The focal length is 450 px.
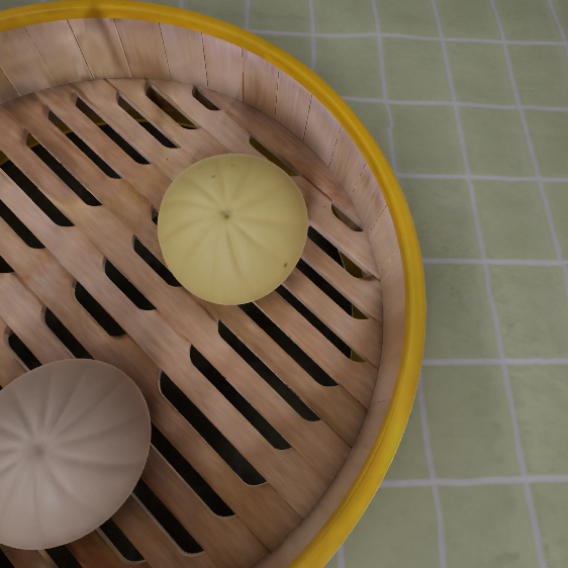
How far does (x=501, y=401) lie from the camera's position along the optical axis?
19.7 cm

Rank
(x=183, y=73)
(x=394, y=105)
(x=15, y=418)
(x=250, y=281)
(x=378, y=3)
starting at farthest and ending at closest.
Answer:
(x=378, y=3) > (x=394, y=105) > (x=183, y=73) > (x=250, y=281) > (x=15, y=418)

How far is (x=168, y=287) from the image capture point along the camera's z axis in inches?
6.84

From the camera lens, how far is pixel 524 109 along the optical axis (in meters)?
0.248

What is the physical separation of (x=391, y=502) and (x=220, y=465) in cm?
7.3

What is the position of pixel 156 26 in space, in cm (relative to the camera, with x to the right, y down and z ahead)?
(-5.2, -10.6, 17.5)

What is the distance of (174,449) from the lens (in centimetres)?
18.2

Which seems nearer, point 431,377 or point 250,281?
point 250,281

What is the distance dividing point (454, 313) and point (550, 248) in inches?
2.56

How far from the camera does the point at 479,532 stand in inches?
7.14

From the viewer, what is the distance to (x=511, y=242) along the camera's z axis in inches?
8.71

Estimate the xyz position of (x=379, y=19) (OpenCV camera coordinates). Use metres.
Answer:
(0.058, -0.160, 0.258)

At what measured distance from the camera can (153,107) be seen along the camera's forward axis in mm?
198

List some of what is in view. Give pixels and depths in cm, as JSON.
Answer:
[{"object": "yellow steamed bun", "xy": [224, 224], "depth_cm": 14.3}, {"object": "bamboo steamer basket", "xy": [107, 66], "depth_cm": 19.5}]

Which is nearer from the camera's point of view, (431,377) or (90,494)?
(90,494)

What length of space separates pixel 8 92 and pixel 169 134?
72 mm

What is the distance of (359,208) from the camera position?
18.7cm

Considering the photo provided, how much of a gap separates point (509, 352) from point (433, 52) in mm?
176
